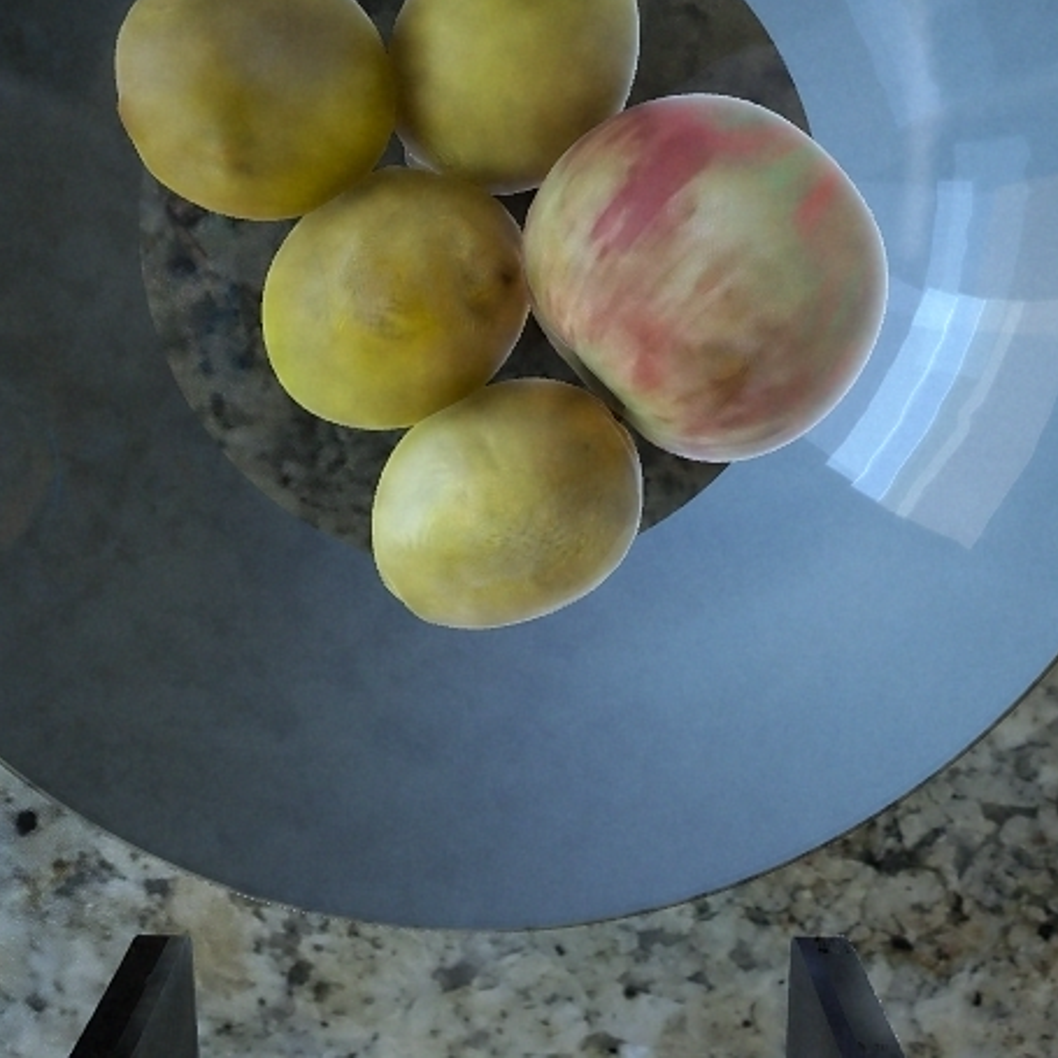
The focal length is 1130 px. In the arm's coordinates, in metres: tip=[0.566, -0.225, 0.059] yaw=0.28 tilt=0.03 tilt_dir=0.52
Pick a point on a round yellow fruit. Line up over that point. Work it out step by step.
Round yellow fruit: pixel (301, 75)
Where the gripper would land: (484, 667)
Gap right in the picture: about -0.038 m
Gap up in the picture: about 0.141 m
Picture right, in the arm's axes = (cos(yaw), sin(yaw)) = (cos(0.28), sin(0.28)) = (0.961, 0.276)
Picture up, in the arm's axes = (-sin(yaw), cos(yaw)) = (-0.276, 0.961)
Move = gap right * picture right + gap up * picture up = -0.038 * (0.961, 0.276) + 0.141 * (-0.276, 0.961) = (-0.075, 0.125) m
Goal = tip + move = (0.566, -0.225) + (-0.075, 0.125) = (0.491, -0.100) m
Length of the move = sqrt((-0.075)^2 + 0.125^2) = 0.146 m
Already lined up (within 0.02 m)? 0.146 >= 0.02, so no
